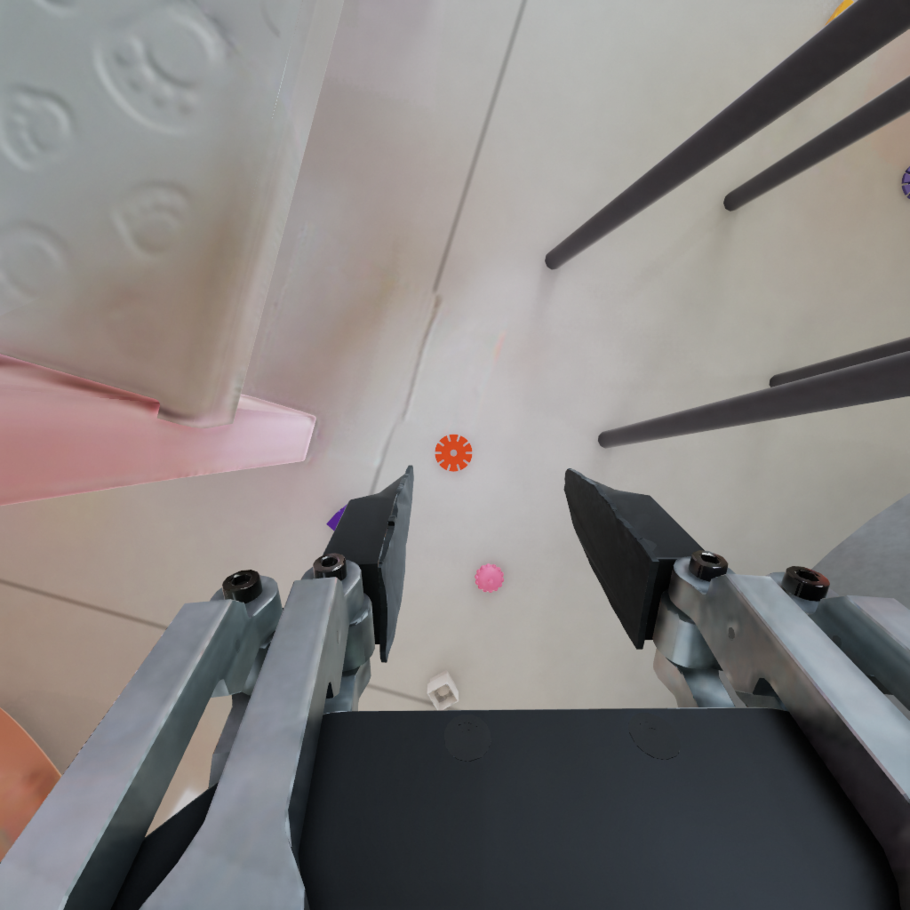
> Please tell me how far I should go up or down in the gripper frame to center on the white square block @ column 438, row 694. (Unit: centimeters)
27.8 cm down
> With respect to the TCP, which is closer, the stool @ column 816, row 60 or the orange notched disc @ column 452, row 460?
the stool
> Distance of the white square block @ column 438, row 694 from the lens? (Unit: centimeters)
36.9 cm
> Tell me how far the end effector's fingertips are from the spot at column 108, row 77. (Unit: centimeters)
22.5 cm
